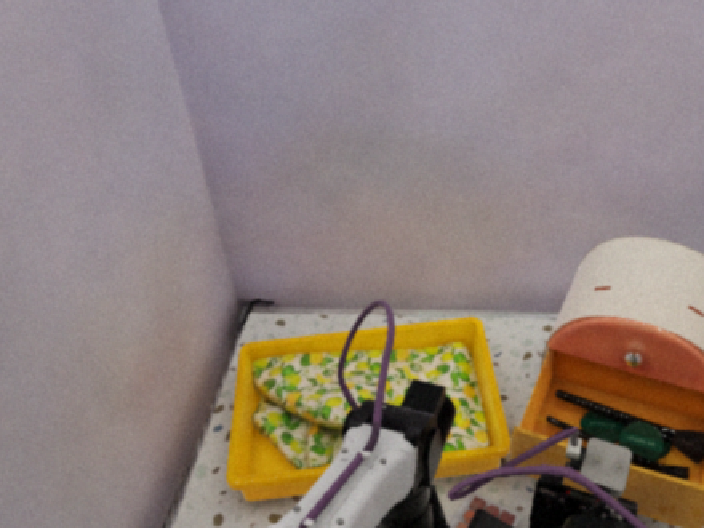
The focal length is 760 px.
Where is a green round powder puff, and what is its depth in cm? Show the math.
Location: (636, 432)
Edges: (622, 428), (663, 449)
Span in the image = √((663 - 622)² + (449 - 428)²) = 46 px
Real span ≈ 5.3 cm
Depth = focal length × real span / span in the image = 760 × 5.3 / 46 = 87.6 cm
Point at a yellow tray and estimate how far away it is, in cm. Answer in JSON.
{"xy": [252, 452], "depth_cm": 108.5}
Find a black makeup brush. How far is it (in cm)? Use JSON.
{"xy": [700, 445], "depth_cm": 92.3}
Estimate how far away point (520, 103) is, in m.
1.06
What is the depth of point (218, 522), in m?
1.00
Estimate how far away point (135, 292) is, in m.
0.96
